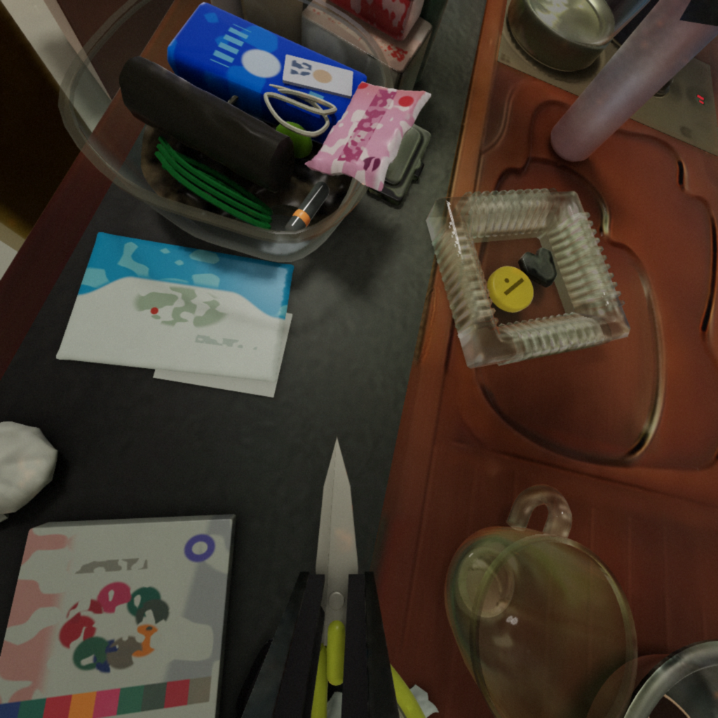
(1) Calculate the gripper-frame translation, excluding approach, that aligns the gripper with the pink snack bag located at (376, 122). Measure in cm. No need to be exact.
Solution: 2 cm to the right and 29 cm up
(2) What's the horizontal offset of the clear glass ashtray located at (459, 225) from the tool tip in this view? Measure in cm. No need to be exact.
Solution: 10 cm to the right
(3) Vertically, in the gripper's view, how far is the dark grey heart-shaped block from the jaws' center line? Measure in cm. No need to be exact.
Solution: 22 cm up
(4) Along the gripper's pointing direction, would the pink snack bag located at (376, 122) lie beyond a 3 cm advance? True or false?
Solution: True
(5) hmm, the white blue flat rectangle located at (131, 306)... left of my hand or right?
Solution: Left
